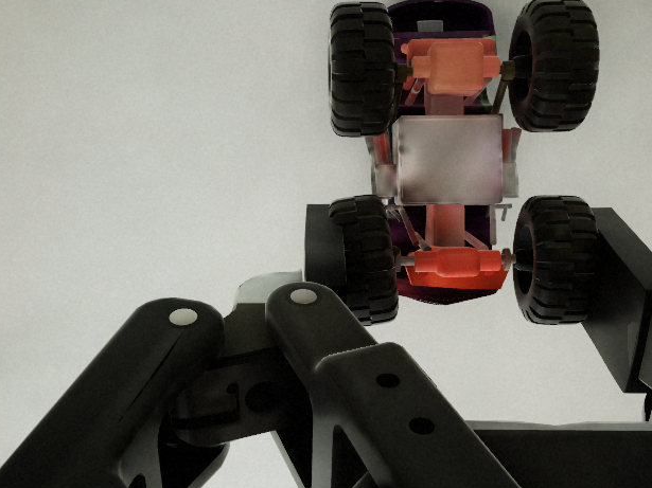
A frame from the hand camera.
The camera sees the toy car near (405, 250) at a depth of 19 cm.
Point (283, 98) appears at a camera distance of 20 cm.
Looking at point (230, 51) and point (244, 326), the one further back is point (230, 51).
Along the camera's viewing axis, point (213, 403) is 11 cm out.
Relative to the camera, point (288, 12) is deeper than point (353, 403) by 10 cm.
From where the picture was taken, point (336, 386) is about 9 cm away.
